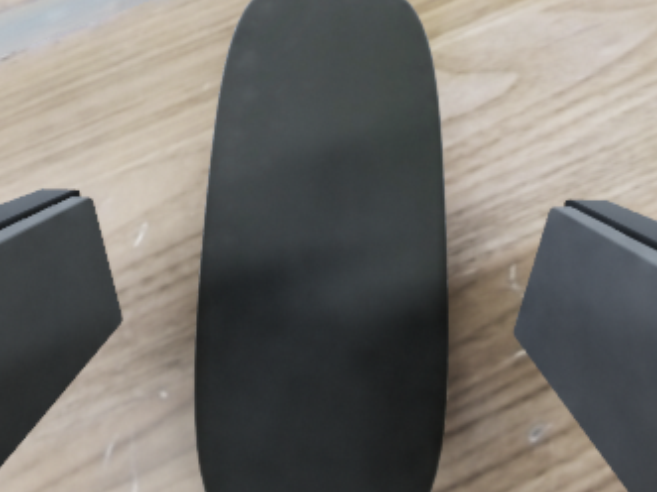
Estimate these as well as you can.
Question: What depth would a depth sensor at the camera report for the black elongated rounded slab at <312, 407>, in cm?
Answer: 8.3 cm

Question: Distance of the point at <126, 64> from the lens, in cm?
Answer: 13.5 cm

Question: From this vantage point, how far off is the point at <147, 221>, in cm?
Answer: 12.5 cm

Question: closest to cam between the point at <519, 256> and the point at <308, 179>?
Answer: The point at <308, 179>

